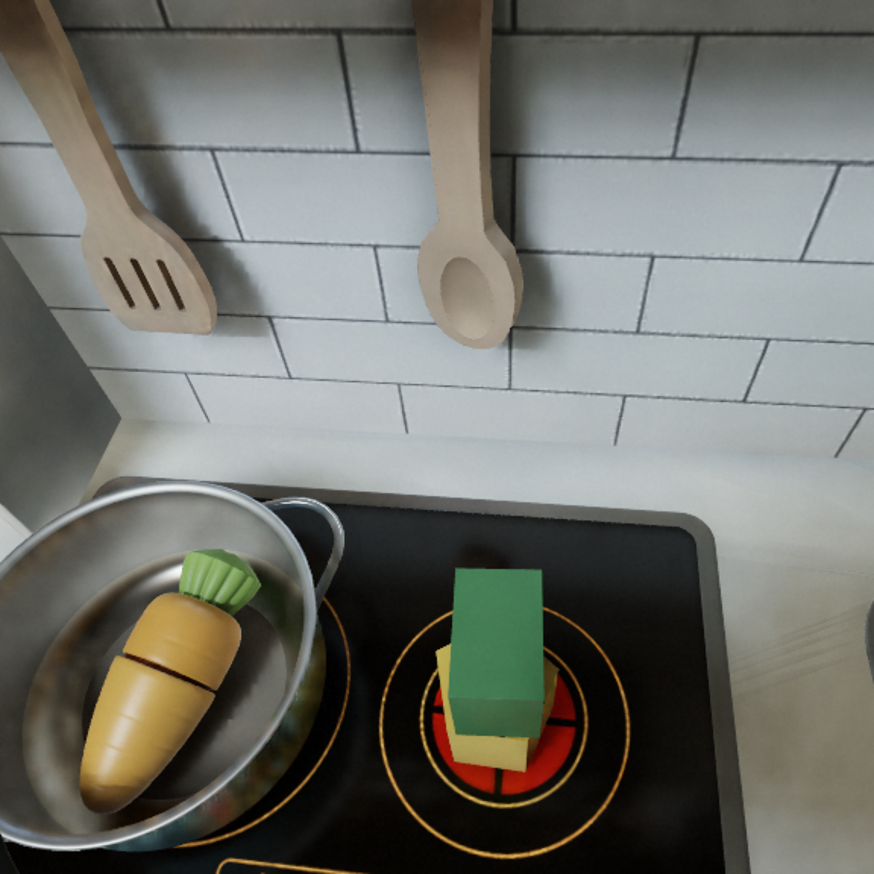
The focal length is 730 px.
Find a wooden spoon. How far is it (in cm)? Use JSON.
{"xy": [468, 275], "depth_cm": 24.5}
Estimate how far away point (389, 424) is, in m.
0.348
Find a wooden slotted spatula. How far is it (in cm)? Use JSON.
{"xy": [178, 293], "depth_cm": 26.6}
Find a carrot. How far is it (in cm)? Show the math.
Location: (146, 739)
Opposite edges: (91, 724), (172, 757)
Size in the image = sqrt((172 - 91)**2 + (757 - 724)**2) = 87 px
Physical size ~ 2.9 cm
Depth = focal length * physical size / size in the image = 730 * 2.9 / 87 = 24.3 cm
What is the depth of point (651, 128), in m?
0.217
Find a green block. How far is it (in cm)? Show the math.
Location: (484, 666)
Opposite edges: (495, 735), (498, 569)
Size in the image = sqrt((498 - 495)**2 + (735 - 569)**2) = 166 px
Physical size ~ 5.0 cm
Depth = focal length * physical size / size in the image = 730 * 5.0 / 166 = 22.0 cm
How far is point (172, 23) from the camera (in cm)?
20.8
